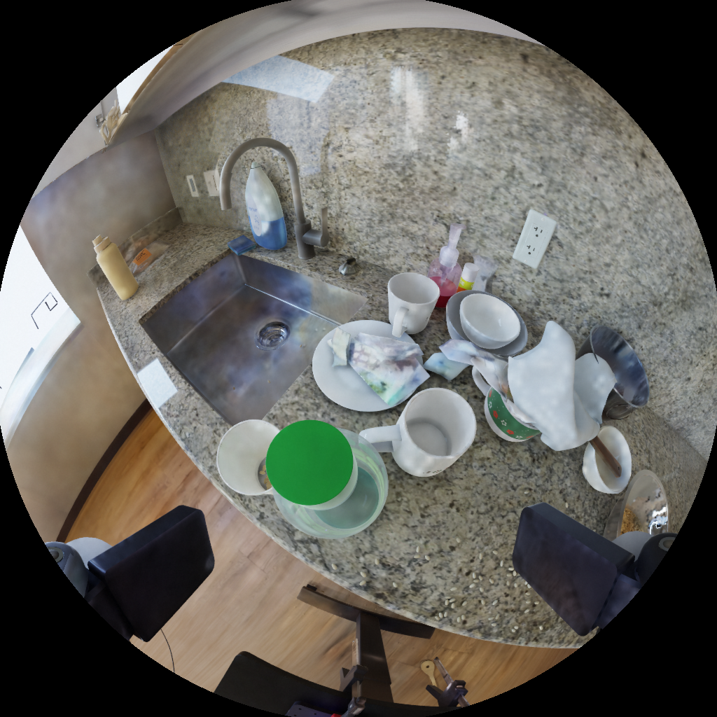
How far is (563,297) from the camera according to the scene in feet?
1.281

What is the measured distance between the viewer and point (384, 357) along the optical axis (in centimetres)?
41.1

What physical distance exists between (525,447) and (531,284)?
0.324m

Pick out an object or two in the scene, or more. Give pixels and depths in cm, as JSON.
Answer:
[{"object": "small white bowl", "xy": [479, 320], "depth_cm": 48.1}, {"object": "white paper cup", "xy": [243, 451], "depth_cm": 28.8}, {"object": "white towel", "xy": [540, 387], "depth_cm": 25.3}, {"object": "crumpled multicoloured sheet", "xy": [377, 368], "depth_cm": 41.0}, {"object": "white plate", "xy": [363, 397], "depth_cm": 39.5}]

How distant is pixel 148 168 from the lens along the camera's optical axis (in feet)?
2.164

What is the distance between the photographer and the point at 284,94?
0.339 meters

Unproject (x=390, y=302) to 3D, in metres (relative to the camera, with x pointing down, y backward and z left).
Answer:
(-0.101, -0.444, -0.058)

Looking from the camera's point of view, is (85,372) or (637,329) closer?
(637,329)

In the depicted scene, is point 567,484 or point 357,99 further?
point 357,99

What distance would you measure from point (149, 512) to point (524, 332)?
1.853 metres

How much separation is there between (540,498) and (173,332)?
103.5 centimetres

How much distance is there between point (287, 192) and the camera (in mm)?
585

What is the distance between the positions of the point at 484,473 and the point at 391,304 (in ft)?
1.072

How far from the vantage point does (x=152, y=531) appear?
3.2 centimetres

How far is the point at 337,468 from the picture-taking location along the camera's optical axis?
0.103m

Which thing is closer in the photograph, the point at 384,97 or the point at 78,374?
the point at 384,97

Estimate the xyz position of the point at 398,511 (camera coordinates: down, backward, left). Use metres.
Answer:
(0.210, -0.297, -0.055)

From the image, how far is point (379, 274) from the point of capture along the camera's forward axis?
60.3 centimetres
